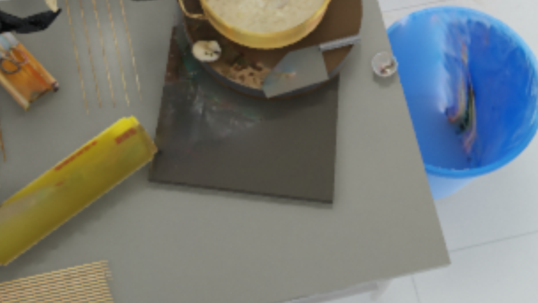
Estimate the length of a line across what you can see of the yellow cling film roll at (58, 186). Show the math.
Real size ≈ 10.4 cm
Edges: (47, 170), (77, 212)
Size in pixels = √((77 - 47)² + (212 - 170)²) = 52 px
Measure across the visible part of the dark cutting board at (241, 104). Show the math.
Real size ≈ 39.0 cm
Edges: (163, 92), (337, 120)
Size in pixels = √((337 - 163)² + (120 - 92)²) = 176 px
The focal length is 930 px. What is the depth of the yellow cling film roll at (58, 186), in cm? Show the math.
Distance = focal length · real size / size in pixels = 930 · 10.4 / 52 = 186.0 cm
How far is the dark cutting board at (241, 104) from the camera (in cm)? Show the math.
Distance = focal length · real size / size in pixels = 930 · 39.0 / 176 = 206.1 cm
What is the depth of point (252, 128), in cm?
204.9
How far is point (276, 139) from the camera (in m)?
2.047
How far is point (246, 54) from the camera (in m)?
2.029
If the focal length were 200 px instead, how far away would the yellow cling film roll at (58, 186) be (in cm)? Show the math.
Distance = focal length · real size / size in pixels = 200 · 10.4 / 52 = 40.0 cm
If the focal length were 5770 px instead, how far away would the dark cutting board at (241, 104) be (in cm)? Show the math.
Distance = focal length · real size / size in pixels = 5770 · 39.0 / 176 = 1278.6 cm
